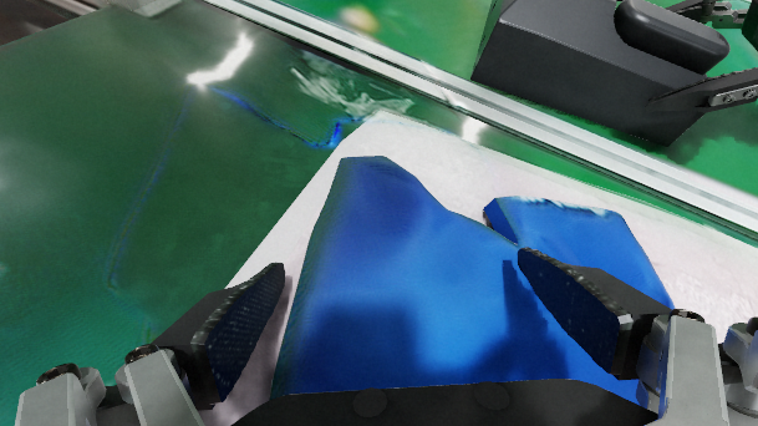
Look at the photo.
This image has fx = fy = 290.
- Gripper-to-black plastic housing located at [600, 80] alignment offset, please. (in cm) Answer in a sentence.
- Along its own axes, the gripper should go toward the black plastic housing located at [600, 80] by 17.8 cm to the right and 10.4 cm up.
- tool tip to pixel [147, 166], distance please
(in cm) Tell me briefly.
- Measured from the fingertips, pixel [147, 166] is 16.3 cm away.
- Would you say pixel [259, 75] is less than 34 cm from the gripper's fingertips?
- yes
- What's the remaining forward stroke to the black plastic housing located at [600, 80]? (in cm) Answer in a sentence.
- Along where the gripper points, the separation between its tips and the black plastic housing located at [600, 80] is 13.1 cm.
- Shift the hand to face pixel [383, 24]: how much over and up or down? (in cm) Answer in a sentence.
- Lining the jaws up with pixel [383, 24] requires a translation of 0.4 cm to the left and 17.2 cm up.
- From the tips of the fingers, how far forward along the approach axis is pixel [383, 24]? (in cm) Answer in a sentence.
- Pixel [383, 24] lies ahead of the gripper tips, along the gripper axis, by 21.6 cm.
